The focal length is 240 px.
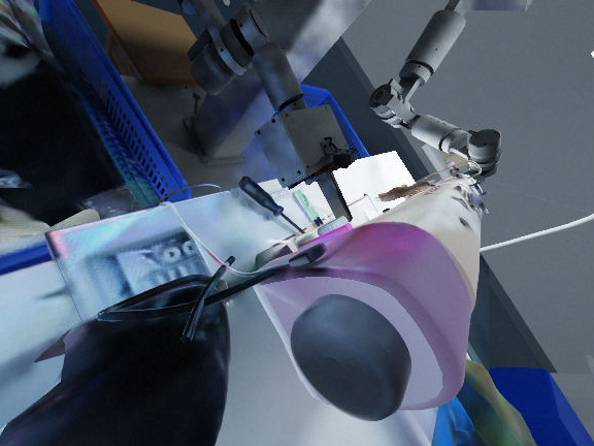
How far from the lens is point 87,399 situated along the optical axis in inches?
4.61

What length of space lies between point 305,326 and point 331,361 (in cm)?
2.6

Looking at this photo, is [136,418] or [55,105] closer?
[136,418]

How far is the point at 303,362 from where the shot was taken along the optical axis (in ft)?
0.57

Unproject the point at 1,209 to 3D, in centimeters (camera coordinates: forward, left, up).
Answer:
(32.4, 49.8, 2.3)

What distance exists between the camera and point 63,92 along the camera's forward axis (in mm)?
441

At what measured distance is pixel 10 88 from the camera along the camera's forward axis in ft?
1.21

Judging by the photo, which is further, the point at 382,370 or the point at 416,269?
the point at 416,269

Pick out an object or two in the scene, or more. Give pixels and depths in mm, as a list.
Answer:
- dark grey disc (335, 367): 158 mm
- blue plastic basket (140, 121): 452 mm
- screwdriver (258, 191): 379 mm

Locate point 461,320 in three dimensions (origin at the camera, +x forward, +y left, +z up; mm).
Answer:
(183, -109, -67)

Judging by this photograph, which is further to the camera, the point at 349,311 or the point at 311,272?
the point at 311,272

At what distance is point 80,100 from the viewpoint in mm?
464

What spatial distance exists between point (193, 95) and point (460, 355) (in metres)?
1.02

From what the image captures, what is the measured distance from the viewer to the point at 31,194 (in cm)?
36.7

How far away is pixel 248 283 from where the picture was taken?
192mm

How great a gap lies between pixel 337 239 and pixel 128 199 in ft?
1.47

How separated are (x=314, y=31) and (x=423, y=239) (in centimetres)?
52.8

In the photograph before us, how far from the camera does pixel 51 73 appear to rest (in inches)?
17.11
